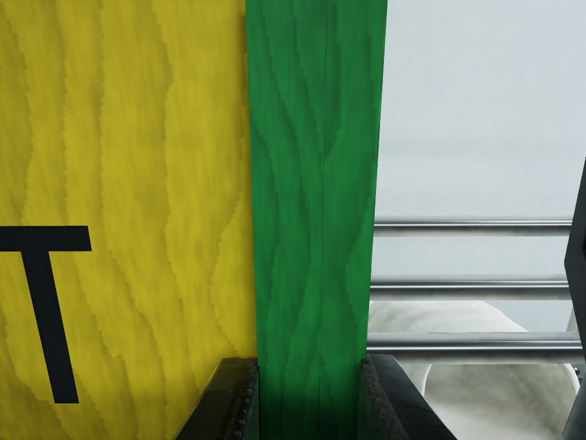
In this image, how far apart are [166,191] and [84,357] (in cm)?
3.3

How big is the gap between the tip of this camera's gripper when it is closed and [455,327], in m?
0.235

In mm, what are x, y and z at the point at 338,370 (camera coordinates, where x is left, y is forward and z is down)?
(-7, 82, 24)

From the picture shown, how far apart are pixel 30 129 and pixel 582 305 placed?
10.3 cm

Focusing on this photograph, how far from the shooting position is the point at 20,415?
0.091m

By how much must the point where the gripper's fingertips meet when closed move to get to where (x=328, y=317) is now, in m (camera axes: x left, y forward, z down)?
(-0.002, -0.010, -0.015)

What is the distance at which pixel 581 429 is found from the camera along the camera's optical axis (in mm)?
97

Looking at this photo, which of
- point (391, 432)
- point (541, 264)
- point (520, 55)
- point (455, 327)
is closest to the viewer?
point (391, 432)

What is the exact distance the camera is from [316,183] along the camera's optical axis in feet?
0.230

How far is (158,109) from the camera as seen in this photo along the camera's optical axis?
7.1 cm

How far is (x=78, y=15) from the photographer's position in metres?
0.066

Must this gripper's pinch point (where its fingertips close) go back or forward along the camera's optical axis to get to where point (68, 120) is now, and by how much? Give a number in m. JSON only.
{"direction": "back", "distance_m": 0.017}

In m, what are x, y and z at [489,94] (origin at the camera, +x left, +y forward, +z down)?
(-0.175, 0.464, -0.112)

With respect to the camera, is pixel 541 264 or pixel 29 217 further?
pixel 541 264

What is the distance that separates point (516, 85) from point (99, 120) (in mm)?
461

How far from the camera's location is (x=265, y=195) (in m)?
0.071

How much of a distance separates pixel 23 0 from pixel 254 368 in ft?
0.195

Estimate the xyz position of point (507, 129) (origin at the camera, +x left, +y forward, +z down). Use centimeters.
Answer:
(-19.8, 47.9, -8.3)

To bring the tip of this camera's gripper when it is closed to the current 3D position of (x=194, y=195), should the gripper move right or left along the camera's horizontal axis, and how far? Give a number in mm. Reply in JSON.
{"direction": "left", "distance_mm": 17}

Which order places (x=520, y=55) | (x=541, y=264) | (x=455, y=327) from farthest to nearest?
(x=541, y=264)
(x=520, y=55)
(x=455, y=327)

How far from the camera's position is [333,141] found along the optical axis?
0.068 metres

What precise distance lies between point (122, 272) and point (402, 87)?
41.9 cm

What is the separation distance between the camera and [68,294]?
0.082 meters

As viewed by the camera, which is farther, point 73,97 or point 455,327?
point 455,327

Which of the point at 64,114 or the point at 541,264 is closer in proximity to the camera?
the point at 64,114

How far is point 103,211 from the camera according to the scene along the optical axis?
0.076 metres
